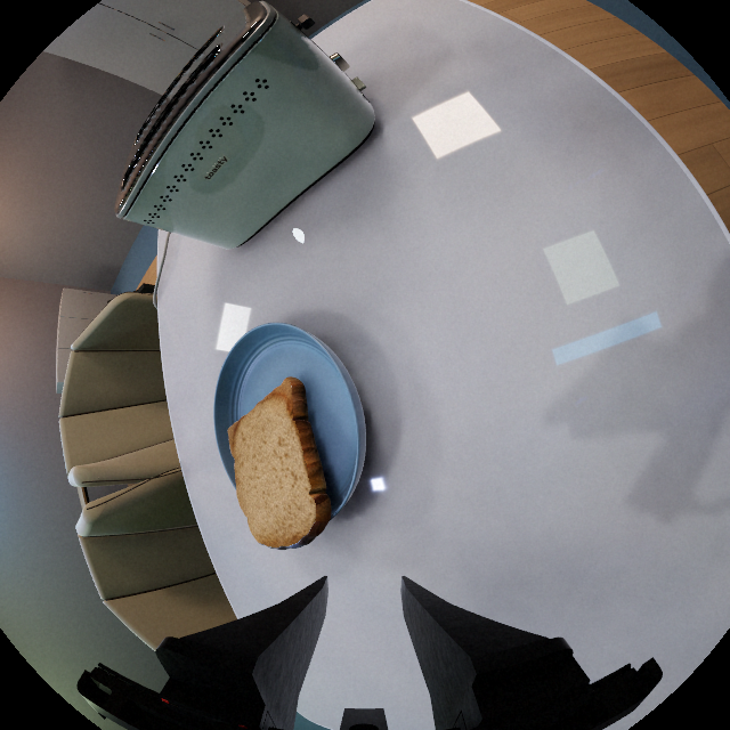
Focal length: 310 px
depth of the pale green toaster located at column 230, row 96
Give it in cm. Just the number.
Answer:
16.7
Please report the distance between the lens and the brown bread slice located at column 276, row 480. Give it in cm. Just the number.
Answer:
26.6
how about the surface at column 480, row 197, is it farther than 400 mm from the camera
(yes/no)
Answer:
No
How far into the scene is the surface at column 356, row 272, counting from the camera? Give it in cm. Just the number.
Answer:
28.1
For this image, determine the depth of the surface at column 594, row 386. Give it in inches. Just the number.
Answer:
6.9
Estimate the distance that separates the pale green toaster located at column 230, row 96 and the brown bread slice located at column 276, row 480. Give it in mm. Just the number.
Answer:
341
